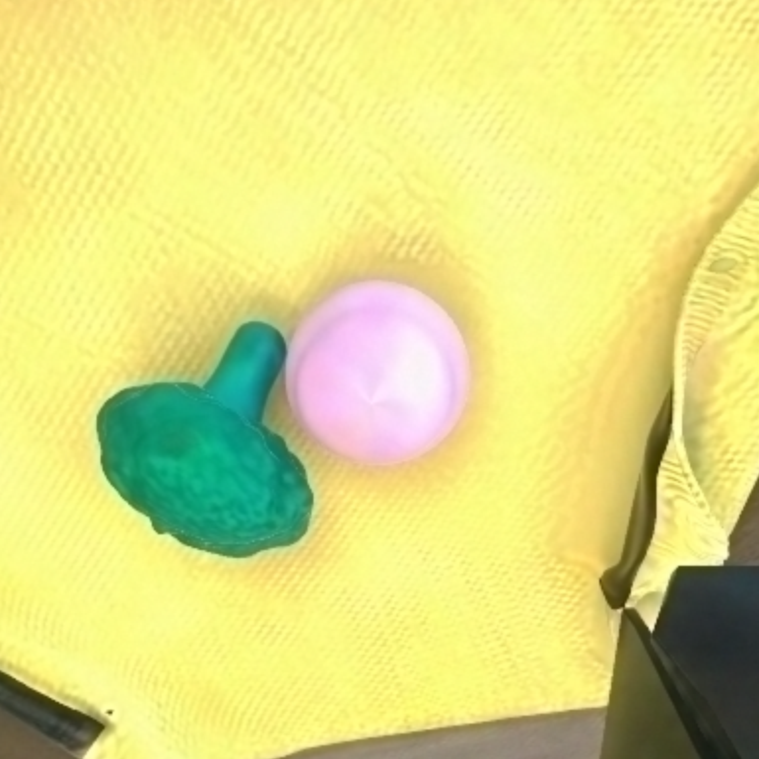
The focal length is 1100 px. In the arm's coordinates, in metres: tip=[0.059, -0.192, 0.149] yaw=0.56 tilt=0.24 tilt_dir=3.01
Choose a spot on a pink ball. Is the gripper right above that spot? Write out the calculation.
Pink ball: pixel (401, 395)
Going straight down, the gripper lands at: (427, 255)
Error right in the picture ~ -0.002 m
Error up in the picture ~ -0.024 m
Picture right, in the arm's axes = (cos(yaw), sin(yaw)) = (cos(0.56), sin(0.56)) = (0.847, 0.531)
Picture up, in the arm's axes = (-sin(yaw), cos(yaw)) = (-0.531, 0.847)
Move = error right * picture right + error up * picture up = -0.002 * (0.847, 0.531) + (-0.024) * (-0.531, 0.847) = (0.011, -0.021) m
New position = tip + move = (0.059, -0.192) + (0.011, -0.021) = (0.070, -0.213) m
Length of the move = sqrt(0.011**2 + (-0.021)**2) = 0.024 m
Lined up (within 0.02 m)? 0.024 >= 0.02, so no
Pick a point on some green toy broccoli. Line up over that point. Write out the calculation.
Green toy broccoli: pixel (164, 468)
Going straight down, the gripper lands at: (427, 255)
Error right in the picture ~ -0.051 m
Error up in the picture ~ -0.039 m
Picture right, in the arm's axes = (cos(yaw), sin(yaw)) = (cos(0.56), sin(0.56)) = (0.847, 0.531)
Picture up, in the arm's axes = (-sin(yaw), cos(yaw)) = (-0.531, 0.847)
Move = error right * picture right + error up * picture up = -0.051 * (0.847, 0.531) + (-0.039) * (-0.531, 0.847) = (-0.022, -0.060) m
New position = tip + move = (0.059, -0.192) + (-0.022, -0.060) = (0.037, -0.252) m
Length of the move = sqrt((-0.022)**2 + (-0.060)**2) = 0.064 m
Lined up before the move (within 0.02 m)? 0.064 >= 0.02, so no
